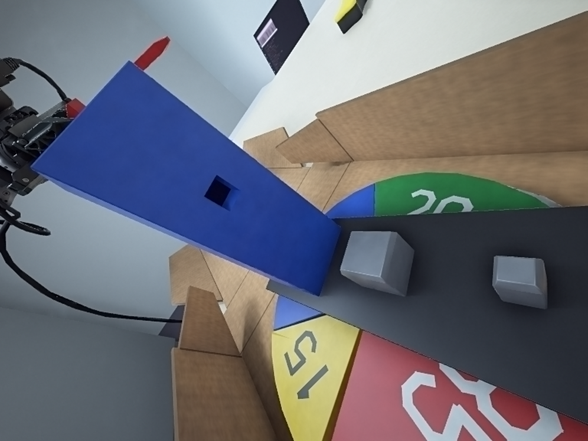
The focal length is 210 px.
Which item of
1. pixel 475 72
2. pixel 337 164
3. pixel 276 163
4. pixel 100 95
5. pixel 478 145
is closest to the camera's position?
pixel 100 95

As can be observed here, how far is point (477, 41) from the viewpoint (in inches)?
5.10

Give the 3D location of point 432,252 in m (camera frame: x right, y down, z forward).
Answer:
(0.040, 0.009, 0.061)

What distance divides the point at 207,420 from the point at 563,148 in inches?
6.51

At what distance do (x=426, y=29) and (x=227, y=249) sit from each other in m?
0.24

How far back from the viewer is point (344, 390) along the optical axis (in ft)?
0.23

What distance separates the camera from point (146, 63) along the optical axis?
144 mm

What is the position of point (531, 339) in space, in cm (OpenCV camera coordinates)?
(4.6, 2.3, 4.1)

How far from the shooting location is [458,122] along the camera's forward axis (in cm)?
8.5

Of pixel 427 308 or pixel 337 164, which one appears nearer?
pixel 427 308

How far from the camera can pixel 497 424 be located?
0.04 meters

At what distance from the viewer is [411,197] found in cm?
8.4

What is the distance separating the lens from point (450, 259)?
0.188ft

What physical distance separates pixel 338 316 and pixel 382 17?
340 millimetres

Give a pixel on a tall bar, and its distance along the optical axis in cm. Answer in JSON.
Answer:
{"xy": [155, 137], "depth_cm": 5.0}

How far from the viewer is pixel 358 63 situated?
0.24 m

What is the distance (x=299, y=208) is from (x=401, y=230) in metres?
0.04

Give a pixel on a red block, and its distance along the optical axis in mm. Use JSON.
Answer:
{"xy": [148, 59], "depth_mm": 142}

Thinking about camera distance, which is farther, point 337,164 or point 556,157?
point 337,164
